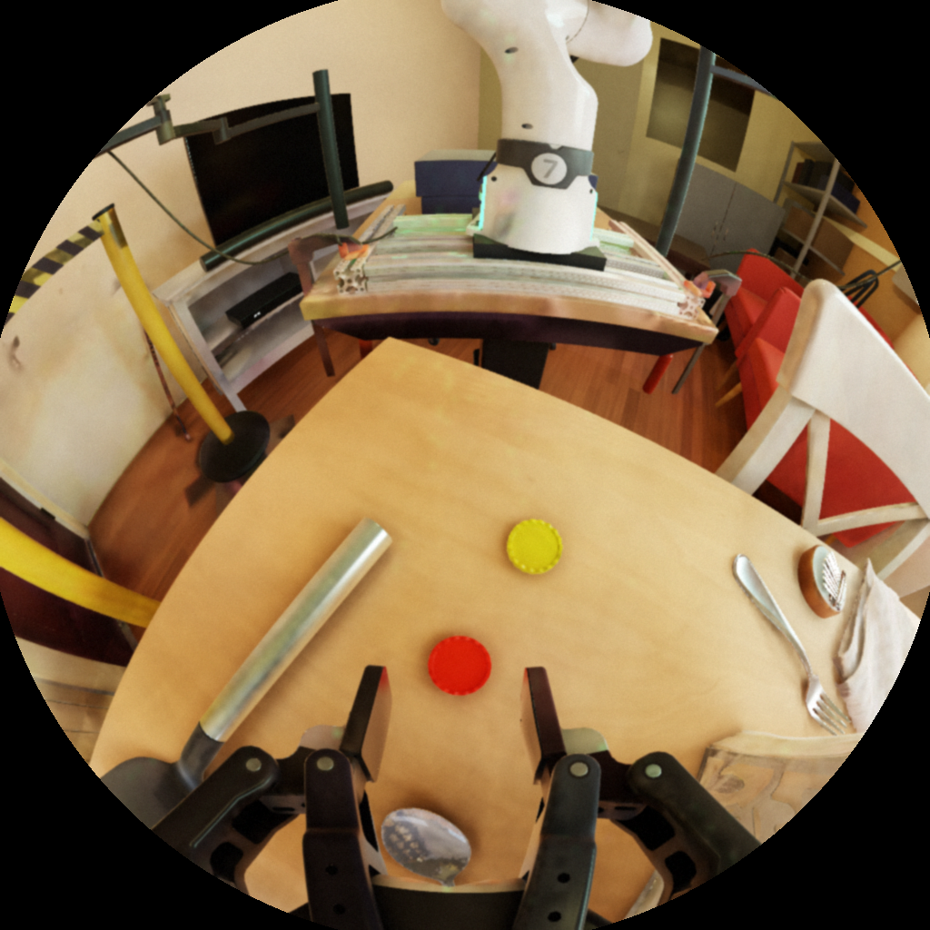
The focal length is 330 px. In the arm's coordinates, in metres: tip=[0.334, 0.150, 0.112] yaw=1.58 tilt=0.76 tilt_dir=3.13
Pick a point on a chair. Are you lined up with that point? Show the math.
Chair: at (816, 351)
Where the gripper would land if it went straight down: (456, 673)
Error right in the image ≈ 0.251 m
Error up in the image ≈ 0.148 m
Image right, in the arm's axes = (cos(yaw), sin(yaw)) = (cos(1.58), sin(1.58)) = (-0.009, 1.000)
Image up, in the arm's axes = (-sin(yaw), cos(yaw)) = (-1.000, -0.009)
Move = error right × image right + error up × image up = 0.251 × (-0.009, 1.000) + 0.148 × (-1.000, -0.009) = (-0.150, 0.250) m
Target = tip + move = (0.334, 0.150) + (-0.150, 0.250) = (0.184, 0.400) m
Length of the move = √((-0.150)² + 0.250²) = 0.292 m
Lined up (within 0.02 m)? 0.292 ≥ 0.02, so no
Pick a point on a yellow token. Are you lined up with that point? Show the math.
Yellow token: at (532, 539)
Where the gripper would land if it went straight down: (456, 673)
Error right in the image ≈ 0.043 m
Error up in the image ≈ 0.074 m
Image right, in the arm's axes = (cos(yaw), sin(yaw)) = (cos(1.58), sin(1.58)) = (-0.009, 1.000)
Image up, in the arm's axes = (-sin(yaw), cos(yaw)) = (-1.000, -0.009)
Move = error right × image right + error up × image up = 0.043 × (-0.009, 1.000) + 0.074 × (-1.000, -0.009) = (-0.074, 0.042) m
Target = tip + move = (0.334, 0.150) + (-0.074, 0.042) = (0.260, 0.192) m
Length of the move = √((-0.074)² + 0.042²) = 0.085 m
Lined up (within 0.02 m)? 0.085 ≥ 0.02, so no
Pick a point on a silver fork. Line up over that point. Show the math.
Silver fork: at (742, 570)
Where the gripper would land if it went straight down: (456, 673)
Error right in the image ≈ 0.200 m
Error up in the image ≈ 0.038 m
Image right, in the arm's axes = (cos(yaw), sin(yaw)) = (cos(1.58), sin(1.58)) = (-0.009, 1.000)
Image up, in the arm's axes = (-sin(yaw), cos(yaw)) = (-1.000, -0.009)
Move = error right × image right + error up × image up = 0.200 × (-0.009, 1.000) + 0.038 × (-1.000, -0.009) = (-0.040, 0.200) m
Target = tip + move = (0.334, 0.150) + (-0.040, 0.200) = (0.294, 0.350) m
Length of the move = √((-0.040)² + 0.200²) = 0.204 m
Already lined up (within 0.02 m)? 0.204 ≥ 0.02, so no
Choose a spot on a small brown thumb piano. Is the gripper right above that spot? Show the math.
Small brown thumb piano: at (816, 559)
Where the gripper would land if it went straight down: (456, 673)
Error right in the image ≈ 0.289 m
Error up in the image ≈ 0.026 m
Image right, in the arm's axes = (cos(yaw), sin(yaw)) = (cos(1.58), sin(1.58)) = (-0.009, 1.000)
Image up, in the arm's axes = (-sin(yaw), cos(yaw)) = (-1.000, -0.009)
Move = error right × image right + error up × image up = 0.289 × (-0.009, 1.000) + 0.026 × (-1.000, -0.009) = (-0.029, 0.289) m
Target = tip + move = (0.334, 0.150) + (-0.029, 0.289) = (0.305, 0.439) m
Length of the move = √((-0.029)² + 0.289²) = 0.290 m
Lined up (within 0.02 m)? 0.290 ≥ 0.02, so no
